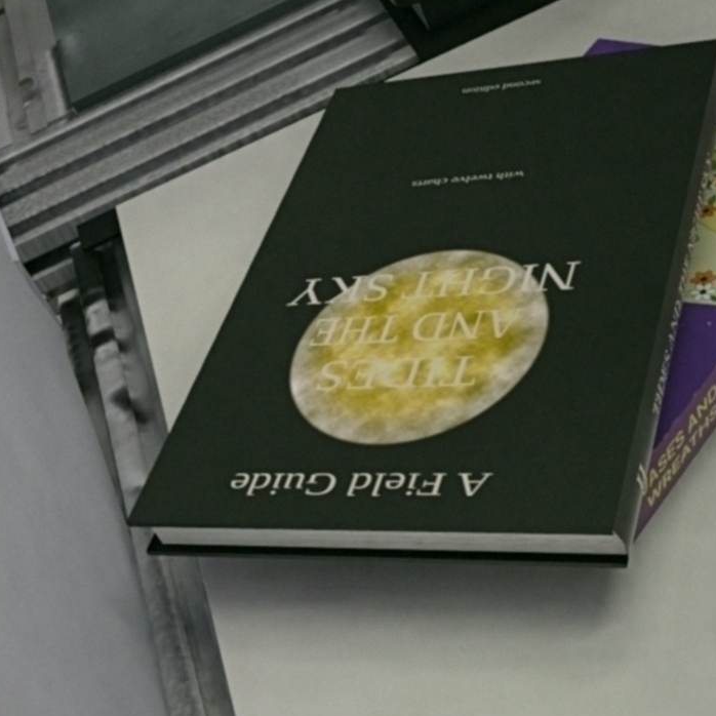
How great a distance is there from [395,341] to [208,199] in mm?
189

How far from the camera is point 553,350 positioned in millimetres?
438

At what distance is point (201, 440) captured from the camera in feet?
1.521

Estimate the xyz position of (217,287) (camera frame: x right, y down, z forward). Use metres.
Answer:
(-0.054, -0.027, 0.580)

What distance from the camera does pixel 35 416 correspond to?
0.511 metres

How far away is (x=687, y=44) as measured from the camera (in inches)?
20.60

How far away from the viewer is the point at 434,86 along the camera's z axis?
22.09 inches

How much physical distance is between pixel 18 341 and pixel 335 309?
0.452 feet

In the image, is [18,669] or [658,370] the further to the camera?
[658,370]

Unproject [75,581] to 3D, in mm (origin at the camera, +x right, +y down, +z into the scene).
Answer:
(-84, 66, 446)

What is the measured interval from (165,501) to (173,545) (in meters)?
0.017

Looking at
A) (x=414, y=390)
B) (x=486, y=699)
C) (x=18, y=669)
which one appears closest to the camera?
(x=18, y=669)

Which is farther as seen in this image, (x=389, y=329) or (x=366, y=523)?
(x=389, y=329)

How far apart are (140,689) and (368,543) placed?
0.282 ft

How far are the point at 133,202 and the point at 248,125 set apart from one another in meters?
0.063

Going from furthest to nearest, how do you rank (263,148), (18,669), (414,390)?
1. (263,148)
2. (414,390)
3. (18,669)

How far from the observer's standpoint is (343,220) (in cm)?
52.1

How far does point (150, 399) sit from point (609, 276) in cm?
20.6

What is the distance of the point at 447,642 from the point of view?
42.1cm

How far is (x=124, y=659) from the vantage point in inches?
17.75

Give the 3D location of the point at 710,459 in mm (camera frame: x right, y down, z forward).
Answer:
(102, 29, 435)

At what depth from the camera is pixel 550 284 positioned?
459mm

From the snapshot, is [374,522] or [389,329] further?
[389,329]
